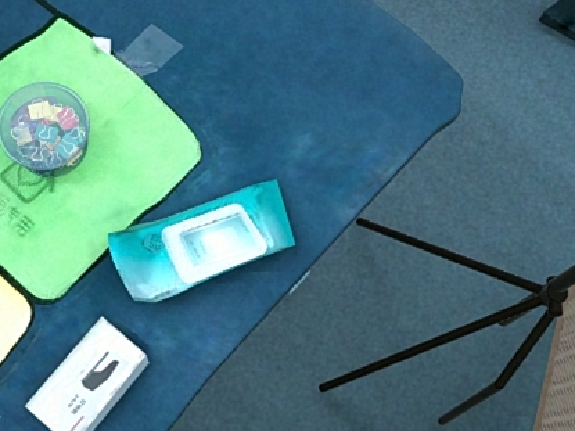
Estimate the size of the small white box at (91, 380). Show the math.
Real size ≈ 12.8 cm
Edge pixels: (49, 429), (127, 339)
Size in the image = √((127 - 49)² + (429 - 339)²) = 119 px
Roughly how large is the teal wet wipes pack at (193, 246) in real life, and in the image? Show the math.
Real size ≈ 21.3 cm
Edge pixels: (117, 272), (286, 215)
Size in the image = √((286 - 117)² + (272 - 215)²) = 178 px
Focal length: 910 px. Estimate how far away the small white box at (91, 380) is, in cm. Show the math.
Depth = focal length × real size / size in the image = 910 × 12.8 / 119 = 97.9 cm
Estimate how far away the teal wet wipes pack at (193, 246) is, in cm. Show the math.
Depth = focal length × real size / size in the image = 910 × 21.3 / 178 = 108.9 cm
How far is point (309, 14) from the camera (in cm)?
120.0
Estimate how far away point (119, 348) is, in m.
1.017
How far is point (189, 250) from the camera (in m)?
1.066
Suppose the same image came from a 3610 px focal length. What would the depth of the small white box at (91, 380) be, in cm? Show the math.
Depth = focal length × real size / size in the image = 3610 × 12.8 / 119 = 388.3 cm
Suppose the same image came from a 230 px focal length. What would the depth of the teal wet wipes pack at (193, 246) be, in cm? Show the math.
Depth = focal length × real size / size in the image = 230 × 21.3 / 178 = 27.5 cm
